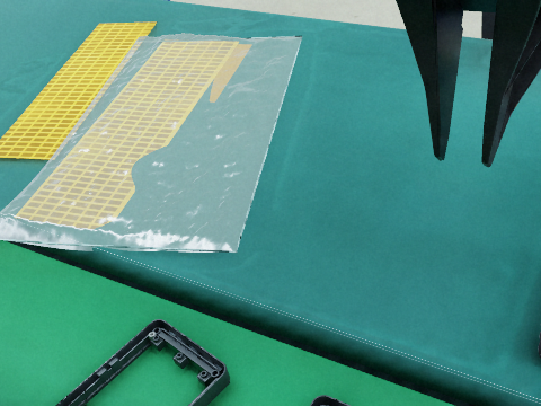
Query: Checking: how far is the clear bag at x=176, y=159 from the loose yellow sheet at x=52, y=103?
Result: Between the clear bag at x=176, y=159 and the loose yellow sheet at x=52, y=103, the distance is 7.3 inches.
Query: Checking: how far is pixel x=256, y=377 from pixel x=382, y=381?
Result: Between pixel x=256, y=377 and pixel x=382, y=381, the distance is 3.0 inches.
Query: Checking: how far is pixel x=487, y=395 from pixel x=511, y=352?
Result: Between pixel x=487, y=395 and pixel x=511, y=352, the distance is 1.2 inches.
